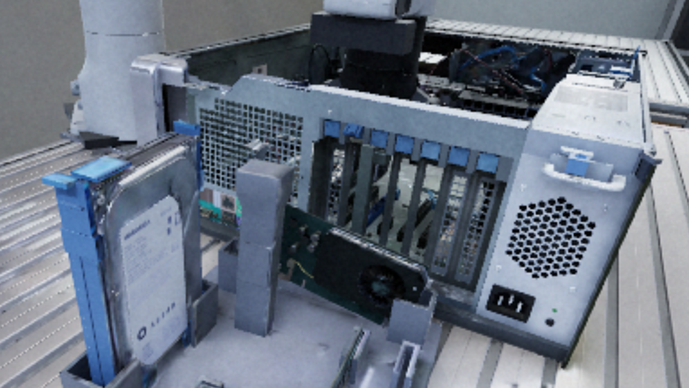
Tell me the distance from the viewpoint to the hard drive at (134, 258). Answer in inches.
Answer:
10.9 inches
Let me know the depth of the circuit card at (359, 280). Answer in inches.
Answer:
15.8 inches
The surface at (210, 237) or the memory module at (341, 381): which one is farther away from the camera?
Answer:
the surface at (210, 237)
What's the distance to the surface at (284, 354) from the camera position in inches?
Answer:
14.4 inches
